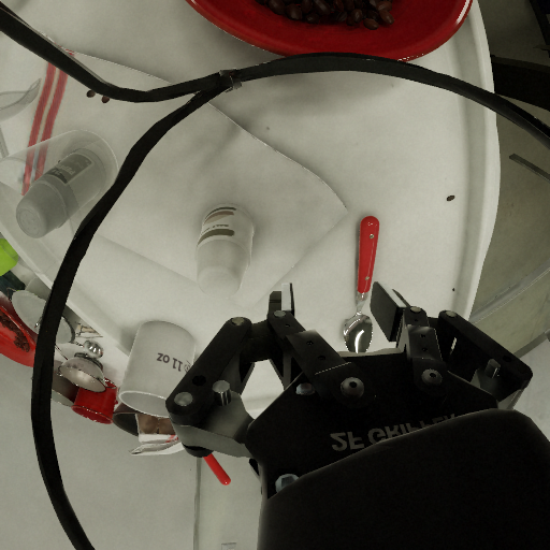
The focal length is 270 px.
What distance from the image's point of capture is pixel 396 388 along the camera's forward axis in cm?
7.5

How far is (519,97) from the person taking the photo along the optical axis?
251 millimetres

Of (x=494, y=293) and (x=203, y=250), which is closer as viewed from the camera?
(x=203, y=250)

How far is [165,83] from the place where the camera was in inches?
5.20

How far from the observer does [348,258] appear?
0.247 m

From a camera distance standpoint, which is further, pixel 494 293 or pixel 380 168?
pixel 494 293

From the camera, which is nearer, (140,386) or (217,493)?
(140,386)

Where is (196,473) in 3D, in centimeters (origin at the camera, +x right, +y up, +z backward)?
(-28.1, -70.5, -74.2)

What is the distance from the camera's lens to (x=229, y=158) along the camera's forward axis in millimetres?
172

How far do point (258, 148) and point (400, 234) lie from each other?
5.91 inches

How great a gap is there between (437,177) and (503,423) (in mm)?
218

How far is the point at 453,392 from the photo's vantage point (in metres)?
0.069

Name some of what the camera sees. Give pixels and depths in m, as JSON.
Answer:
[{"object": "white salt shaker", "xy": [214, 252], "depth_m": 0.160}, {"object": "red handled spoon", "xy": [356, 335], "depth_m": 0.320}]

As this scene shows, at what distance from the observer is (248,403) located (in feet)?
1.494

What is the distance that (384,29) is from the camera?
0.096 m

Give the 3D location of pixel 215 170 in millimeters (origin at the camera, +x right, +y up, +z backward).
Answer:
(-42, 75, -178)

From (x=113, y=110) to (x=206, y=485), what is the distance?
42.49 inches

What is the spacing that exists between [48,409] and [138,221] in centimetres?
18.7
